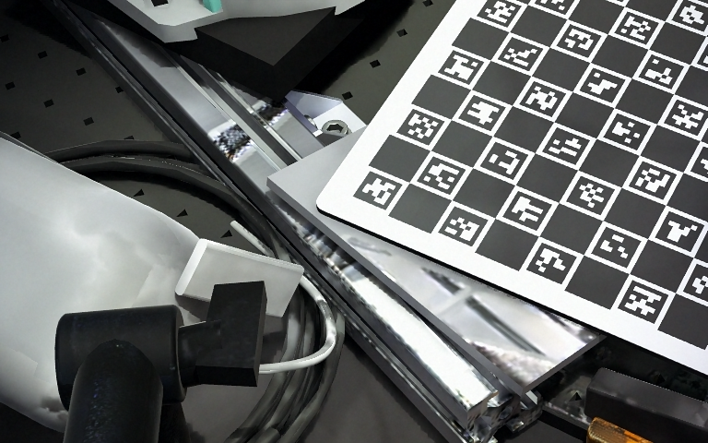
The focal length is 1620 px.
Which one is farther, camera-wise: pixel 338,388 or pixel 5,16?
=> Pixel 5,16
checking depth order, pixel 182,390 or pixel 204,313 nearer the camera?
=> Pixel 182,390
Pixel 588,47 is how far from pixel 397,136?
=> 10.2 cm
